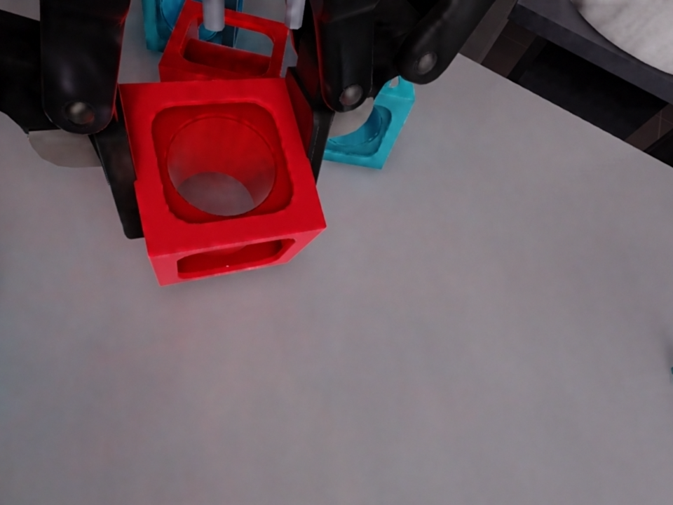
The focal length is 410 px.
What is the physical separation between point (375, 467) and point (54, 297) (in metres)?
0.129

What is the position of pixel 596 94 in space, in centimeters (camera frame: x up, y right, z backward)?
(14.3, 23.4, -39.4)

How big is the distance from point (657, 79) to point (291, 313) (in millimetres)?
323

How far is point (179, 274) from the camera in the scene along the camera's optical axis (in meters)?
0.126

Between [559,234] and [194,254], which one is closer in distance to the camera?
[194,254]

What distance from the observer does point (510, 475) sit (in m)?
0.156

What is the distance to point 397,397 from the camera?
0.159m

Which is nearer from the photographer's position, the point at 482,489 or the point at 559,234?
the point at 482,489

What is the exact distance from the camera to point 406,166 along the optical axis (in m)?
0.220

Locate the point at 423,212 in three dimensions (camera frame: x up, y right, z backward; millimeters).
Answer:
(19, 42, -207)

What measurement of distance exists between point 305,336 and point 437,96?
17.5 cm

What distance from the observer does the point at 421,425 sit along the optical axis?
0.156 m

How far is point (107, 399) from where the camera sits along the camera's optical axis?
13.1 cm

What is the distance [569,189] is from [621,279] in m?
0.056

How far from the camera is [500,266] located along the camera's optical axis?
20.4 cm

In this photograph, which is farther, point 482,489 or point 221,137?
point 482,489

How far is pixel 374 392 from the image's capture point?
0.516 ft
